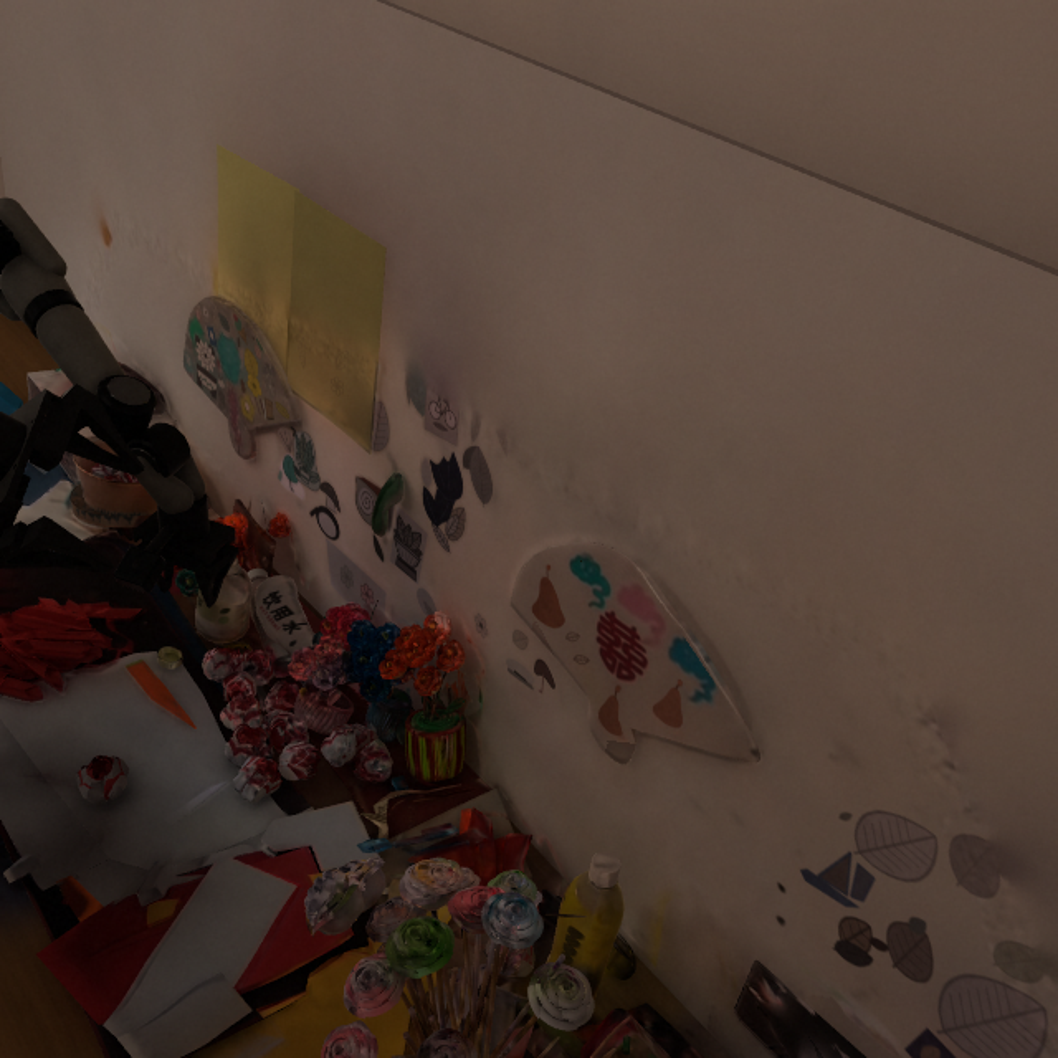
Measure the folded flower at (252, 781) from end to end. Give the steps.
Real size ≈ 5.2 cm
Endpoints: (239, 793), (275, 762)
Size in the image = √((275 - 239)² + (793 - 762)²) = 48 px
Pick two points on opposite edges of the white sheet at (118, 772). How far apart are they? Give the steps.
Real size ≈ 20.3 cm
Endpoints: (69, 806), (209, 710)
Size in the image = √((209 - 69)² + (806 - 710)²) = 170 px
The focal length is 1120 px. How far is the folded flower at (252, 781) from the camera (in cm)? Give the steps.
Distance = focal length × real size / size in the image = 1120 × 5.2 / 48 = 121.3 cm
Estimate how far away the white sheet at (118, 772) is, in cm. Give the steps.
Distance = focal length × real size / size in the image = 1120 × 20.3 / 170 = 133.7 cm
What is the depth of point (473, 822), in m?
1.30
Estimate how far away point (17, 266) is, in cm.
130.1
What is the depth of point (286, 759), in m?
1.32
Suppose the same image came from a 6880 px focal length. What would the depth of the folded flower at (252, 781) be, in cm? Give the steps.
Distance = focal length × real size / size in the image = 6880 × 5.2 / 48 = 745.3 cm
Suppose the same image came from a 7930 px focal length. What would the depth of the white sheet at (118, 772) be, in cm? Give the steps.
Distance = focal length × real size / size in the image = 7930 × 20.3 / 170 = 946.9 cm
